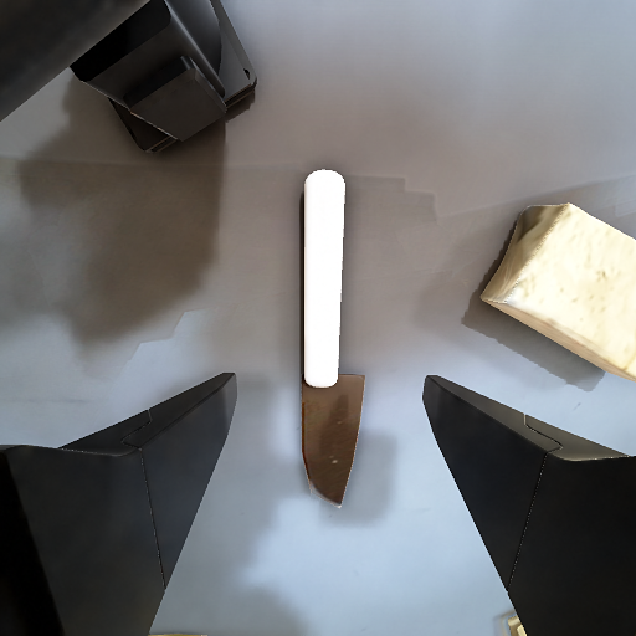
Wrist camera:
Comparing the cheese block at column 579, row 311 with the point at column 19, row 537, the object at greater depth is the cheese block at column 579, row 311.
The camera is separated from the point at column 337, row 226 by 15 centimetres.
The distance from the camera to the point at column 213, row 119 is 14 centimetres.
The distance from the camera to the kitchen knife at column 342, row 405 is 19 centimetres.
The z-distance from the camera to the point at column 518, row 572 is 7 centimetres.
